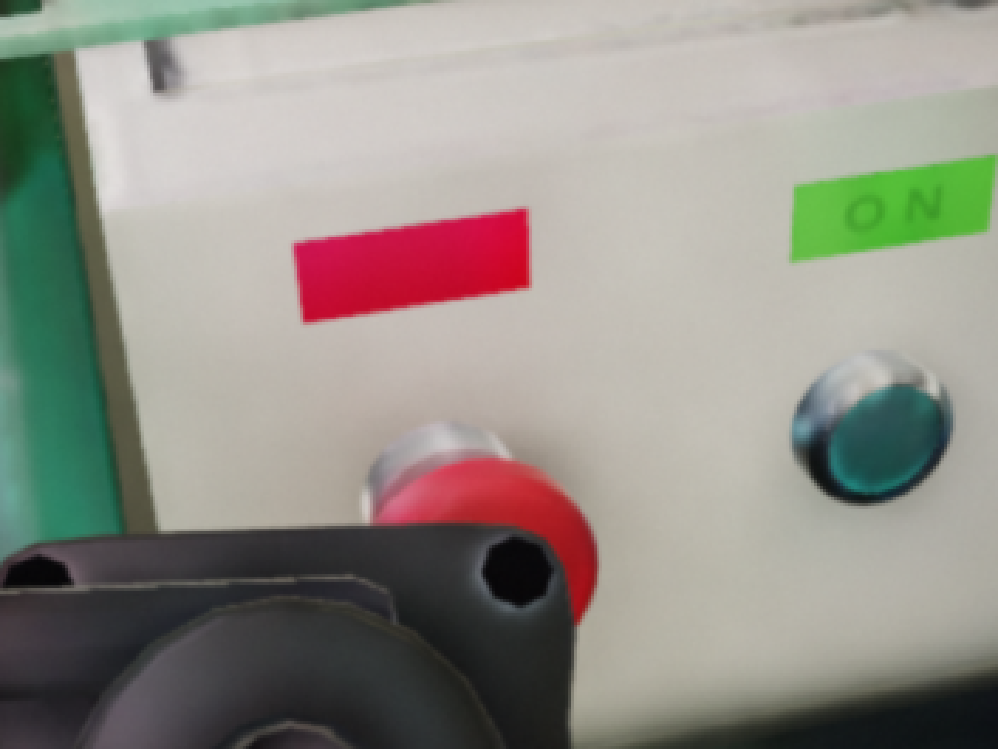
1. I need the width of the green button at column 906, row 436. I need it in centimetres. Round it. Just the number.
2
